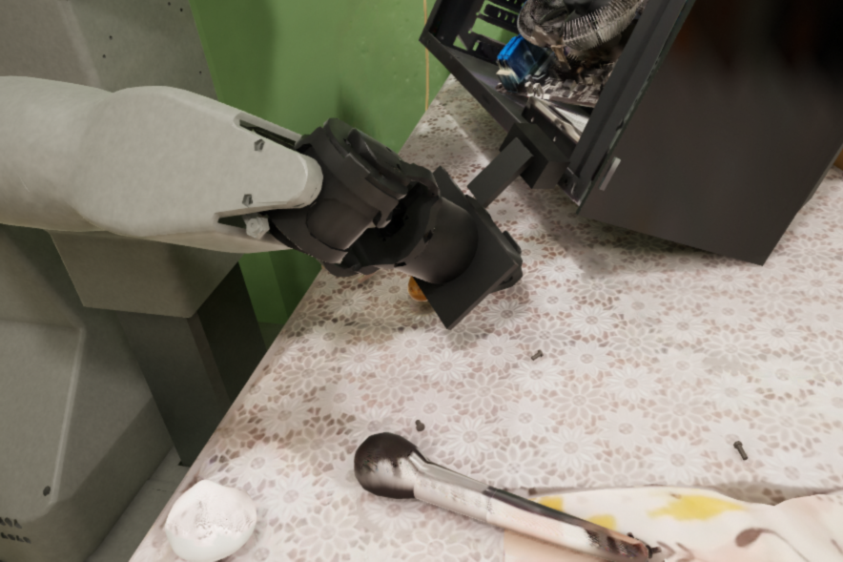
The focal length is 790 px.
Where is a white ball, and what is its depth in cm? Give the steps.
Location: (219, 519)
Edges: (169, 513), (251, 534)
Span in pixels = √((251 - 169)² + (534 - 513)²) = 85 px
Physical span ≈ 4.7 cm
Depth = focal length · physical span / span in pixels = 790 · 4.7 / 85 = 43.7 cm
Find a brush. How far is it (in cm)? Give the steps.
Location: (407, 470)
Edges: (354, 455), (609, 528)
Span in pixels = √((609 - 354)² + (528 - 455)²) = 265 px
Physical span ≈ 15.2 cm
Depth = focal length · physical span / span in pixels = 790 · 15.2 / 265 = 45.3 cm
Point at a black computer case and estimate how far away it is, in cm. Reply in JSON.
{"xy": [684, 111], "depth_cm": 52.6}
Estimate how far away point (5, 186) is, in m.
0.503
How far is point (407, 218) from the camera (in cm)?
49.6
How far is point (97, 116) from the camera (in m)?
0.482
